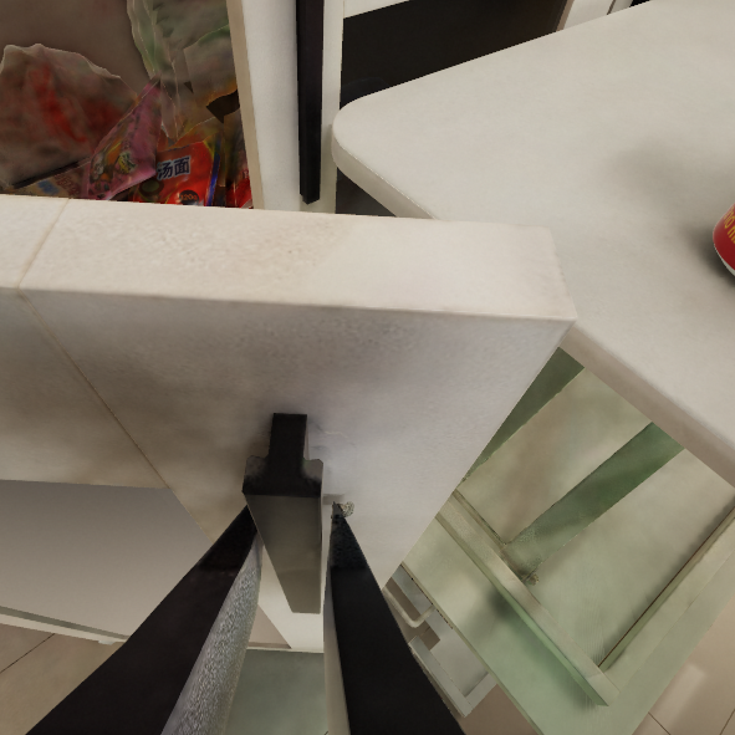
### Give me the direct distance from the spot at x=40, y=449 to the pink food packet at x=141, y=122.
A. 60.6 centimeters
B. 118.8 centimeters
A. 60.6 centimeters

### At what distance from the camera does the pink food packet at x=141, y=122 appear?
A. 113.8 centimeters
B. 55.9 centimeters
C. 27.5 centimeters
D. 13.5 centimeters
B. 55.9 centimeters

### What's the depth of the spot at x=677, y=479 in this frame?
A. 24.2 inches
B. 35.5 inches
A. 24.2 inches

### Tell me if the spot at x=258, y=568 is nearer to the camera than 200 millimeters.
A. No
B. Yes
B. Yes

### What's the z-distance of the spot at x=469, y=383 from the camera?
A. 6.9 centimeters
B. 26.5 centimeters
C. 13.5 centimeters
A. 6.9 centimeters

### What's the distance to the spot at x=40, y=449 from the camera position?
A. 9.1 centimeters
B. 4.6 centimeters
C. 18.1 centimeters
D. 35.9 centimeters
A. 9.1 centimeters

